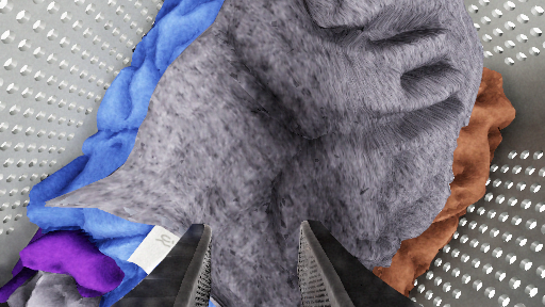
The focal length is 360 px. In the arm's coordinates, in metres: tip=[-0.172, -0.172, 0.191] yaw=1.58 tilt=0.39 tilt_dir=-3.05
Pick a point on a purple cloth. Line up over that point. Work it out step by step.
Purple cloth: at (101, 270)
Going straight down, the gripper lands at: (257, 207)
Offset right in the picture ≈ -0.101 m
Offset up in the picture ≈ -0.043 m
Picture right, in the arm's axes = (cos(yaw), sin(yaw)) = (cos(1.58), sin(1.58)) = (-0.009, 1.000)
Picture up, in the arm's axes = (-sin(yaw), cos(yaw)) = (-1.000, -0.009)
Move = offset right × picture right + offset up × picture up = -0.101 × (-0.009, 1.000) + (-0.043) × (-1.000, -0.009) = (0.044, -0.101) m
Goal = tip + move = (-0.172, -0.172) + (0.044, -0.101) = (-0.128, -0.273) m
Length of the move = √(0.044² + (-0.101)²) = 0.110 m
Already lined up (within 0.02 m)? 0.110 ≥ 0.02, so no
